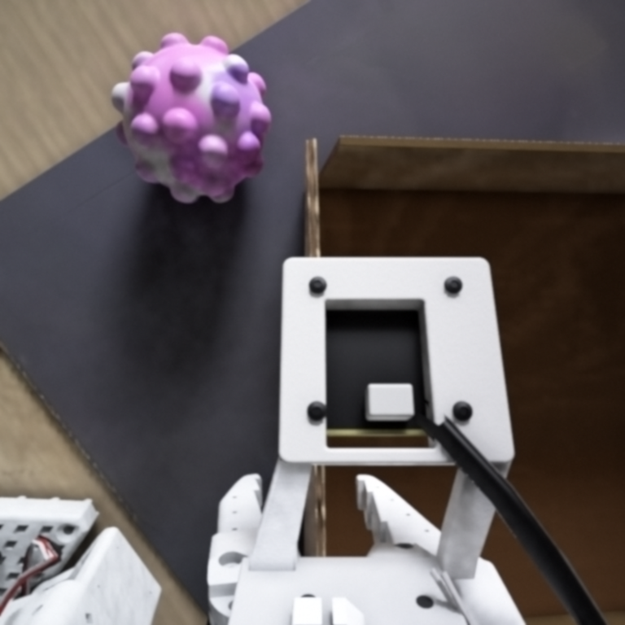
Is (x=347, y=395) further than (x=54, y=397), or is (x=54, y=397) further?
(x=54, y=397)

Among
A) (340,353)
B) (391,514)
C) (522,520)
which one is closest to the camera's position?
(522,520)

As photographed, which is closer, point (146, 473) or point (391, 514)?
point (391, 514)

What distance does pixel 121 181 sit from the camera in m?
0.23

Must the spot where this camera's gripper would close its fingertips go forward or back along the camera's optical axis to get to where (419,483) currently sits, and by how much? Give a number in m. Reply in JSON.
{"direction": "forward", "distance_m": 0.071}

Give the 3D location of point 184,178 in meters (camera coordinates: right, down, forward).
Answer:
(-0.049, -0.052, 0.185)

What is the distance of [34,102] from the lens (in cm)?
22.7

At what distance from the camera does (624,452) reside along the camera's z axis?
265 millimetres

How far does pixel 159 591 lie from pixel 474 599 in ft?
0.56

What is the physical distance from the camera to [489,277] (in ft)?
0.35

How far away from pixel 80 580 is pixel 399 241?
199 mm

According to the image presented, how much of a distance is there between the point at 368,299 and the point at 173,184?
0.12m

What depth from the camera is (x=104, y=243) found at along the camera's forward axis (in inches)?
9.20

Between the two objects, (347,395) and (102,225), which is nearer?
(347,395)

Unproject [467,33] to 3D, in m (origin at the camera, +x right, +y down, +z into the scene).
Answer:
(0.077, -0.139, 0.240)

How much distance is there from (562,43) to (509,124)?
0.159 ft

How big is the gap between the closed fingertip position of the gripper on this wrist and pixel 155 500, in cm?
10.9

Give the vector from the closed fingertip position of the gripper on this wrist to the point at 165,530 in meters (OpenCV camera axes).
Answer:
(-0.077, 0.049, 0.066)

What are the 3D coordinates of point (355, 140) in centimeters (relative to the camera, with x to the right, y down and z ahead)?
(1.4, -5.5, 15.3)

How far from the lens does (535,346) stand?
254 millimetres

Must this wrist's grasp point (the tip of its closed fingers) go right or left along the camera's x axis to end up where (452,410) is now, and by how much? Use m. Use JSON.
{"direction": "right", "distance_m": 0.027}

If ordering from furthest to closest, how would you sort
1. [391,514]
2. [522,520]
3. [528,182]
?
[528,182] → [391,514] → [522,520]

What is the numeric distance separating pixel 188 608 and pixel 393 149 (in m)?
0.25

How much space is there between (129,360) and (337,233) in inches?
4.79

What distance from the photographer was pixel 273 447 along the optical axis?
0.822 feet

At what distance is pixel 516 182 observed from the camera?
21.9 centimetres

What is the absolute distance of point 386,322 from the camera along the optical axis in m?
0.11
